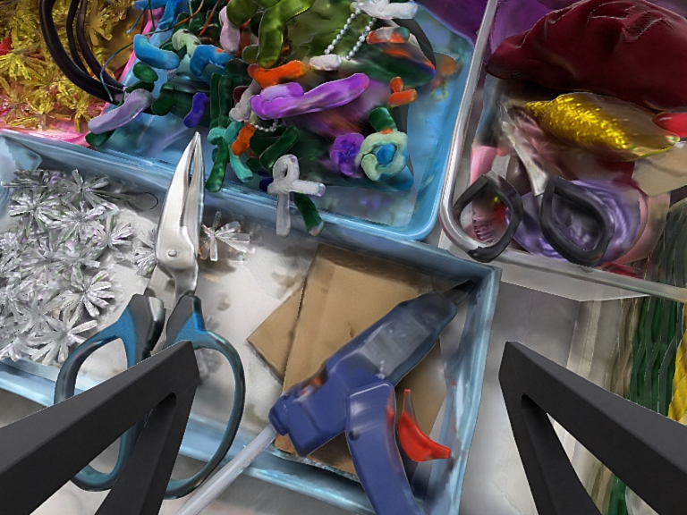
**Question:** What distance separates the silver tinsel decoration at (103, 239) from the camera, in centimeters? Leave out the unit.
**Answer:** 25

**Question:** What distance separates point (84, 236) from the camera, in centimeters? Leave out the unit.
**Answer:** 25

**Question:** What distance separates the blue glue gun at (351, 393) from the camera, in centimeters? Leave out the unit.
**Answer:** 19

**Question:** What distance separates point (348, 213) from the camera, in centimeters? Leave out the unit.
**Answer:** 26

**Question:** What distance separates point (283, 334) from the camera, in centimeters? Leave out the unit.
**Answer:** 23

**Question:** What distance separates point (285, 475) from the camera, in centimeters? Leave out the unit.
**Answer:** 19

